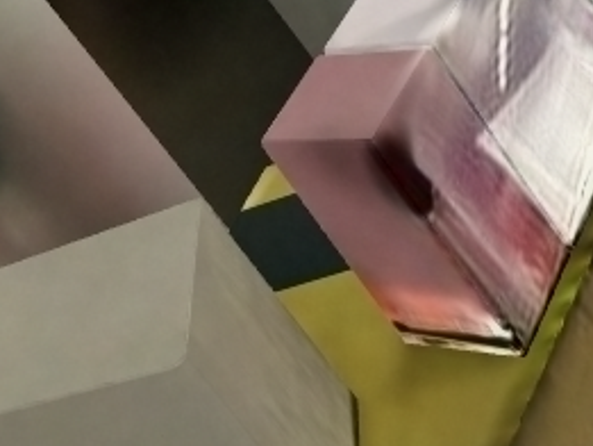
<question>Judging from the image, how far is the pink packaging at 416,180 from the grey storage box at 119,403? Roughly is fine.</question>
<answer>0.4 m.</answer>
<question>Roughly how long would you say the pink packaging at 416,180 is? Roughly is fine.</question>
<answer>0.4 m.</answer>
